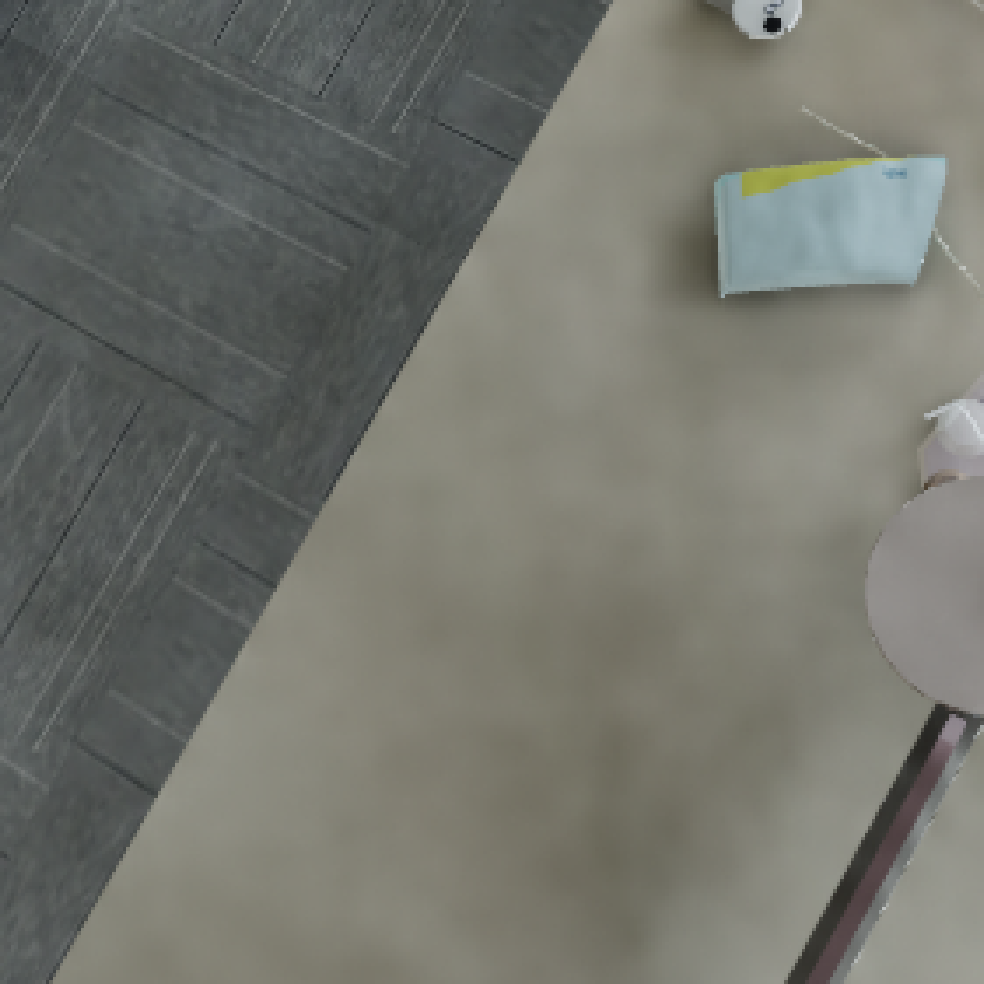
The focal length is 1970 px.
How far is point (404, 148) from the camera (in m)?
2.780
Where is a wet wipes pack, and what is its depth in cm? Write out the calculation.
Position in the image: (754, 208)
Edge pixels: (717, 231), (934, 219)
Apparent size = sqrt((934 - 717)**2 + (231 - 219)**2) = 217 px
Physical size ~ 19.2 cm
Distance = focal length * physical size / apparent size = 1970 * 19.2 / 217 = 174.3 cm
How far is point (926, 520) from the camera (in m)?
1.620
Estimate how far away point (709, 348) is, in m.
1.850
